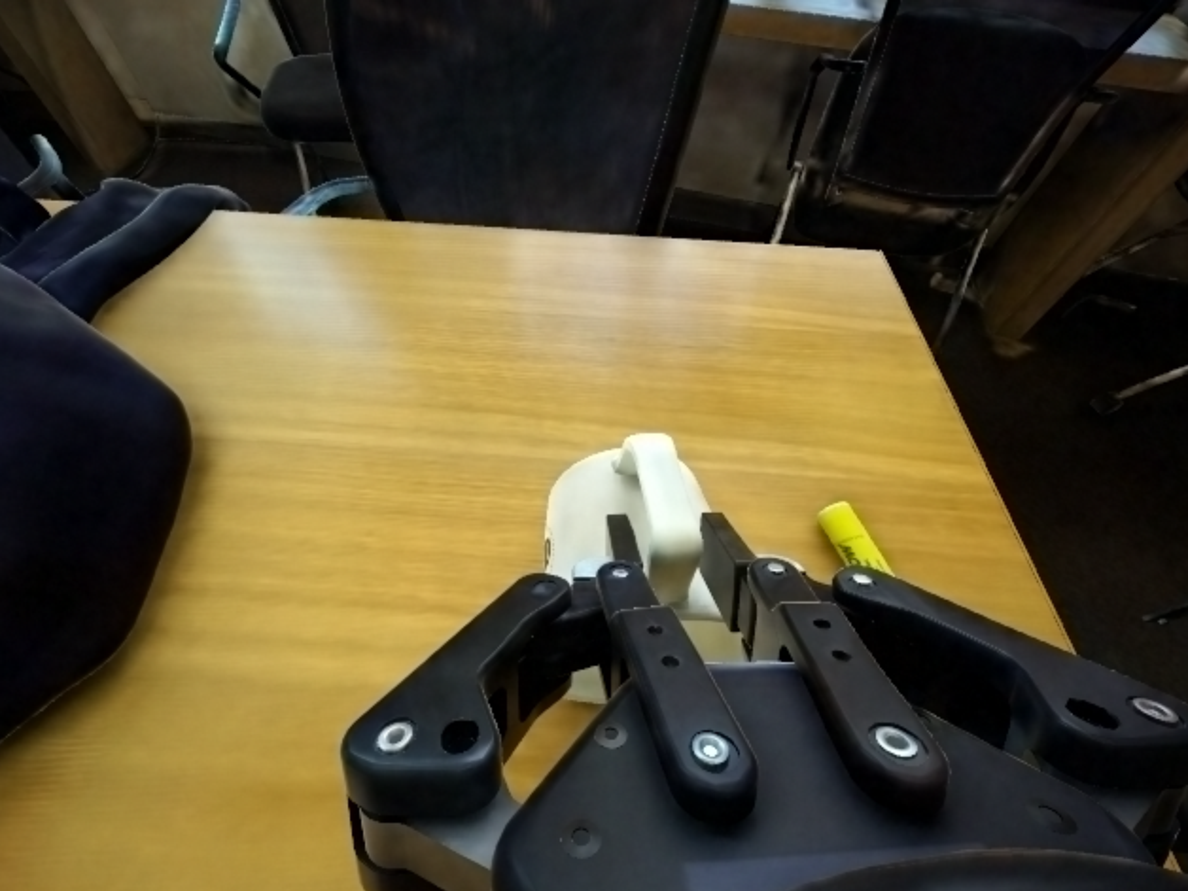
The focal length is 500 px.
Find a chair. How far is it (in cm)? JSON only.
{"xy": [941, 178], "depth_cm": 104.5}
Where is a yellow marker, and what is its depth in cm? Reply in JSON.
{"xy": [840, 534], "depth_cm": 27.3}
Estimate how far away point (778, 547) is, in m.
0.284
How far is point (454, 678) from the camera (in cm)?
8.7
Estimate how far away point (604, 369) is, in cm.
35.9
